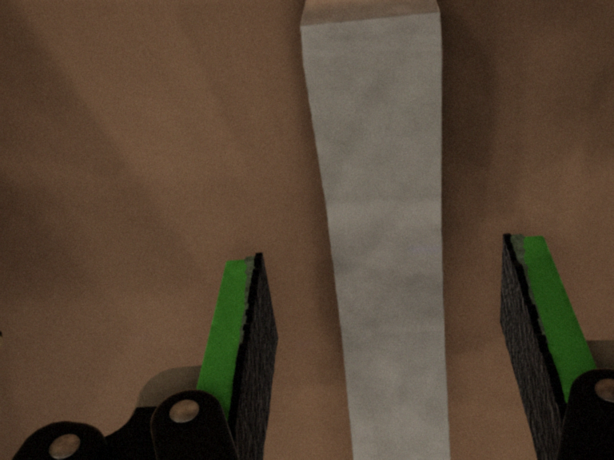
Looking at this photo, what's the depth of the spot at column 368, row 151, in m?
0.141

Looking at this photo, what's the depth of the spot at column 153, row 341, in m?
0.209

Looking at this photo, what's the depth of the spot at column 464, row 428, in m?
0.221

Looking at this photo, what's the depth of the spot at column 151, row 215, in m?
0.186

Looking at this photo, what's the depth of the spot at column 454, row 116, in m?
0.166

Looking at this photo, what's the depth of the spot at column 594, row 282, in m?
0.189

